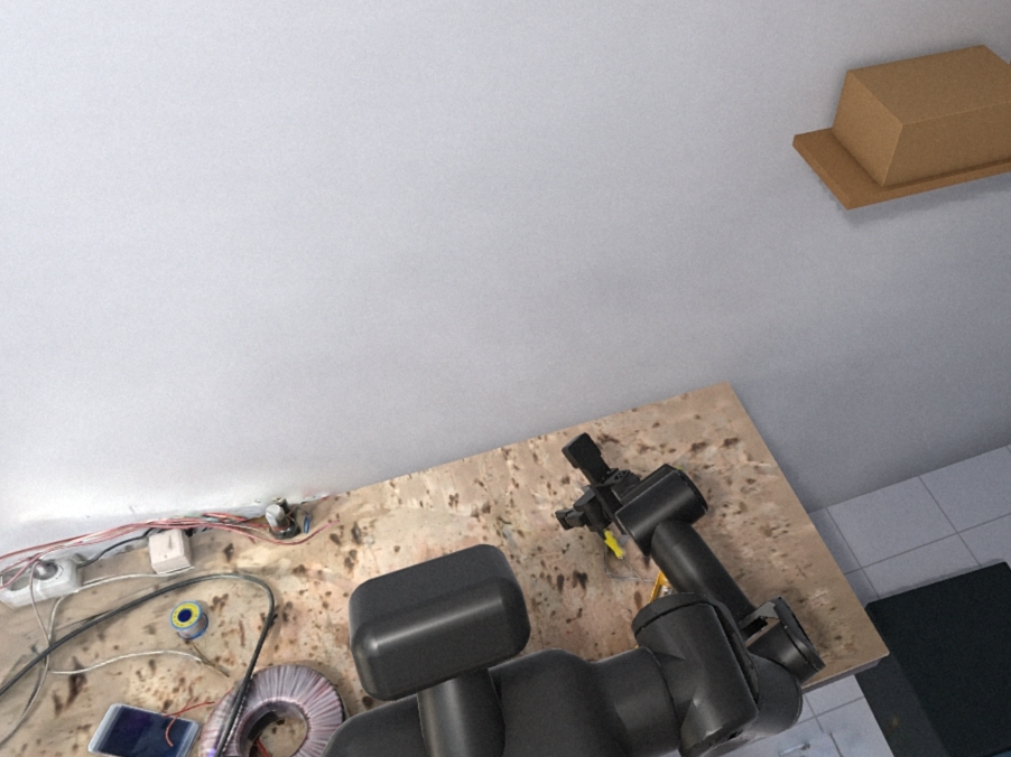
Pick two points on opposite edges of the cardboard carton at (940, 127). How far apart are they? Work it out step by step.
Real size ≈ 18.5 cm
Endpoints: (927, 55), (949, 171)
Apparent size = sqrt((949 - 927)^2 + (171 - 55)^2) = 118 px
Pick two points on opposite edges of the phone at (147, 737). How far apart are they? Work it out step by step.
Real size ≈ 15.3 cm
Endpoints: (99, 726), (192, 748)
Apparent size = sqrt((192 - 99)^2 + (748 - 726)^2) = 96 px
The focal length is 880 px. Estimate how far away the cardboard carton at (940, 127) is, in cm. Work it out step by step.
Distance from the camera = focal length * real size / apparent size = 880 * 18.5 / 118 = 138.0 cm
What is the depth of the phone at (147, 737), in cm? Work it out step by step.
Distance from the camera = focal length * real size / apparent size = 880 * 15.3 / 96 = 140.2 cm
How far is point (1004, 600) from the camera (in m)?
2.045
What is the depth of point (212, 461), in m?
1.456
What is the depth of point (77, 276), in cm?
112.1
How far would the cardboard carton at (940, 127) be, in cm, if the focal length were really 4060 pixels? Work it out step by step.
Distance from the camera = focal length * real size / apparent size = 4060 * 18.5 / 118 = 636.5 cm
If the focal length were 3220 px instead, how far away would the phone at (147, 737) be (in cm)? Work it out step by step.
Distance from the camera = focal length * real size / apparent size = 3220 * 15.3 / 96 = 513.2 cm
